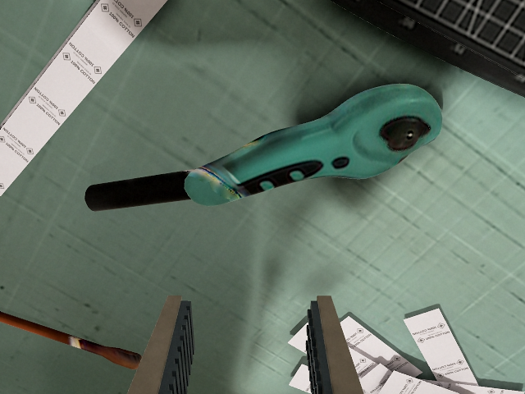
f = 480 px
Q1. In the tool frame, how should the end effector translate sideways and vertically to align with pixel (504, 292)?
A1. right by 153 millimeters, down by 81 millimeters

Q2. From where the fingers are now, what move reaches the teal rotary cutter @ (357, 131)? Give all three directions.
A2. right by 51 millimeters, up by 26 millimeters, forward by 113 millimeters

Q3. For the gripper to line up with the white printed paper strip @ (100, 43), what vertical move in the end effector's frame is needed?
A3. up by 64 millimeters

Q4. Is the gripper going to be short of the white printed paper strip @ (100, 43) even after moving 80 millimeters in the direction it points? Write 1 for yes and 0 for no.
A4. 1

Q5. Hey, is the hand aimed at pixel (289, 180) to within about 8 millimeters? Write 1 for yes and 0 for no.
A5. 0

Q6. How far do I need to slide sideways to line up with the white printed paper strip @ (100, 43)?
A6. left by 80 millimeters

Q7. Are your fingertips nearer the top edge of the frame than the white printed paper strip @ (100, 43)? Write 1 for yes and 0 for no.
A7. 0

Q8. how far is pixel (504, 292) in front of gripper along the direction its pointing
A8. 124 millimeters

